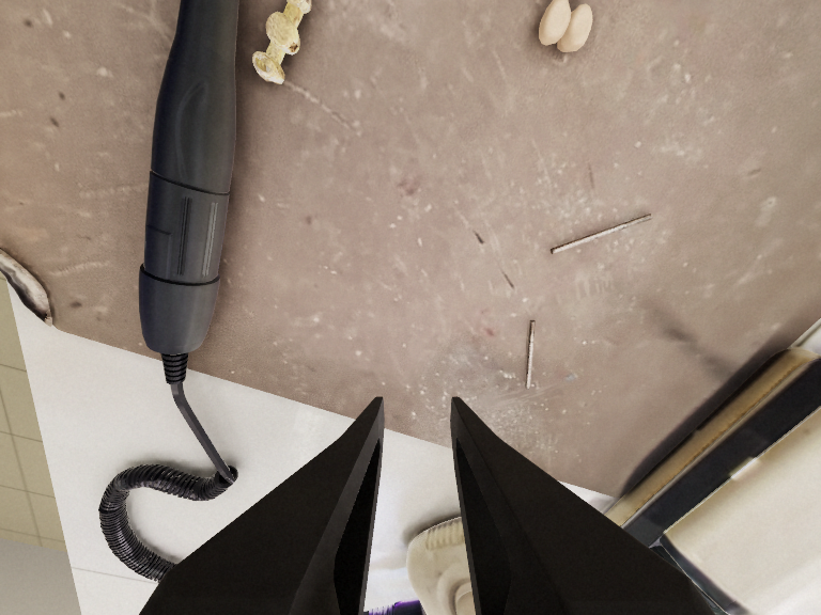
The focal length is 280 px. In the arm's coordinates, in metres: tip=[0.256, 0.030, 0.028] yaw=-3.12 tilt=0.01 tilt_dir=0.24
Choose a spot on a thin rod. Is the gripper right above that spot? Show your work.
Thin rod: at (624, 224)
Where the gripper would land: (416, 344)
Error right in the image ~ 0.094 m
Error up in the image ~ 0.065 m
Image right, in the arm's axes = (cos(yaw), sin(yaw)) = (cos(-3.12), sin(-3.12)) = (-1.000, -0.022)
Image up, in the arm's axes = (-sin(yaw), cos(yaw)) = (0.022, -1.000)
Move = error right * image right + error up * image up = 0.094 * (-1.000, -0.022) + 0.065 * (0.022, -1.000) = (-0.093, -0.067) m
Target = tip + move = (0.256, 0.030) + (-0.093, -0.067) = (0.163, -0.037) m
Length of the move = sqrt((-0.093)**2 + (-0.067)**2) = 0.115 m
Lined up (within 0.02 m)? 0.115 >= 0.02, so no
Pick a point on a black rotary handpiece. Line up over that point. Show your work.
Black rotary handpiece: at (188, 155)
Where the gripper would land: (416, 344)
Error right in the image ~ -0.084 m
Error up in the image ~ 0.093 m
Image right, in the arm's axes = (cos(yaw), sin(yaw)) = (cos(-3.12), sin(-3.12)) = (-1.000, -0.022)
Image up, in the arm's axes = (-sin(yaw), cos(yaw)) = (0.022, -1.000)
Move = error right * image right + error up * image up = -0.084 * (-1.000, -0.022) + 0.093 * (0.022, -1.000) = (0.086, -0.091) m
Target = tip + move = (0.256, 0.030) + (0.086, -0.091) = (0.342, -0.061) m
Length of the move = sqrt(0.086**2 + (-0.091)**2) = 0.125 m
Lined up before moving (within 0.02 m)? 0.125 >= 0.02, so no
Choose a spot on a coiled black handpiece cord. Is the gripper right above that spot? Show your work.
Coiled black handpiece cord: at (110, 502)
Where the gripper would land: (416, 344)
Error right in the image ~ -0.220 m
Error up in the image ~ -0.124 m
Image right, in the arm's axes = (cos(yaw), sin(yaw)) = (cos(-3.12), sin(-3.12)) = (-1.000, -0.022)
Image up, in the arm's axes = (-sin(yaw), cos(yaw)) = (0.022, -1.000)
Move = error right * image right + error up * image up = -0.220 * (-1.000, -0.022) + (-0.124) * (0.022, -1.000) = (0.217, 0.129) m
Target = tip + move = (0.256, 0.030) + (0.217, 0.129) = (0.473, 0.159) m
Length of the move = sqrt(0.217**2 + 0.129**2) = 0.252 m
Lined up (within 0.02 m)? 0.252 >= 0.02, so no
